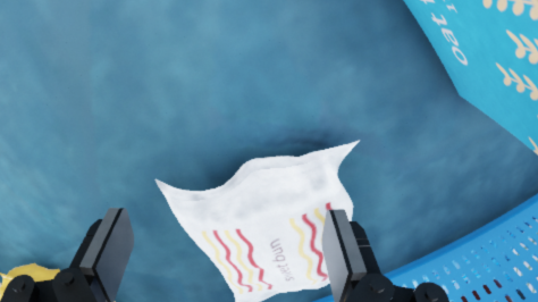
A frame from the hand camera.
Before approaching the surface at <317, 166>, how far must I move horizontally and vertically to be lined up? 41 mm to the right / 18 mm up
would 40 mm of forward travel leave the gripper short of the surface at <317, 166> no
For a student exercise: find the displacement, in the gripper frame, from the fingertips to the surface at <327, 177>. 45 mm to the right / 14 mm up / 11 mm forward
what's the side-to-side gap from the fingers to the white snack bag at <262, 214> 16 mm to the right
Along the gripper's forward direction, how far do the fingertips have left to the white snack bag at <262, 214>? 6 mm
